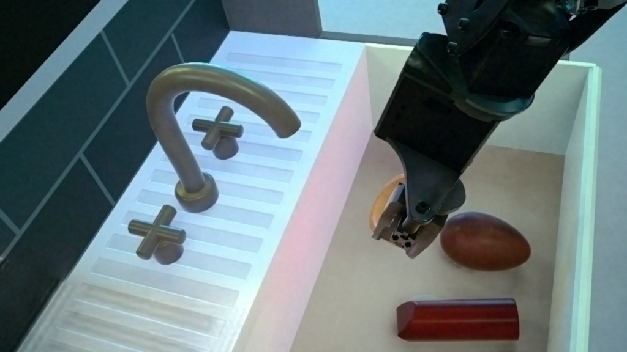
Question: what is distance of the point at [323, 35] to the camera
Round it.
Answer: 0.47 m.

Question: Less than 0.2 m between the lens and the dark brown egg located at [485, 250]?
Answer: Nope.

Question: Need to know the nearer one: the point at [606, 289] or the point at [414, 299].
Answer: The point at [414, 299].

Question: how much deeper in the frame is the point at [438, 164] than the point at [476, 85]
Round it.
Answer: 0.04 m.

